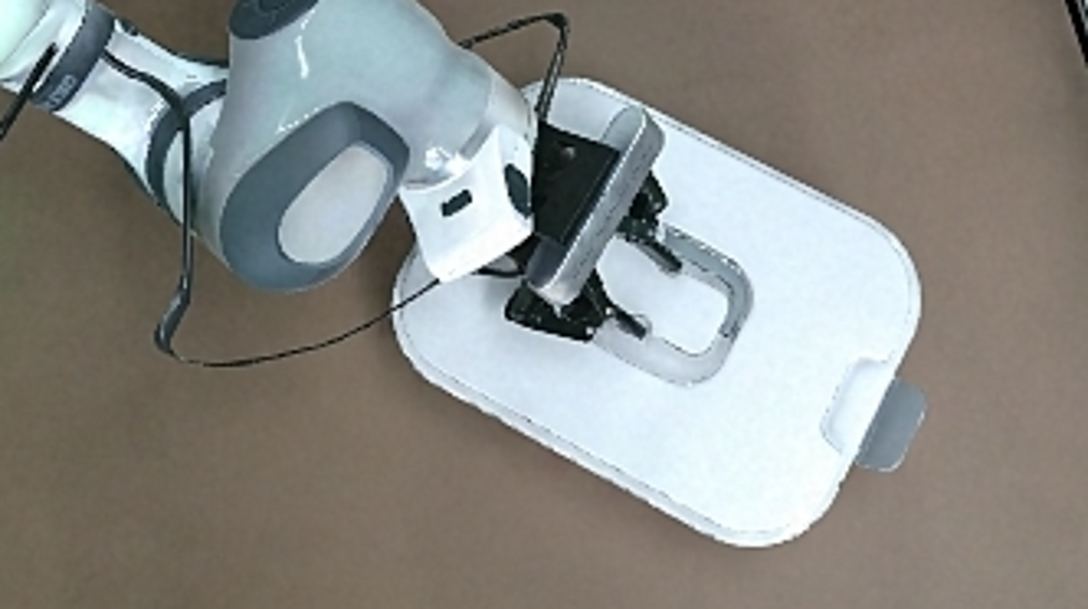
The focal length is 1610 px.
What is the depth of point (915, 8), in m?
1.326
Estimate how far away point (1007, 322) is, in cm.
123.3
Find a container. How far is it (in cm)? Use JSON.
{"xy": [893, 424], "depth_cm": 108.5}
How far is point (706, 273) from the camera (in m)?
1.104
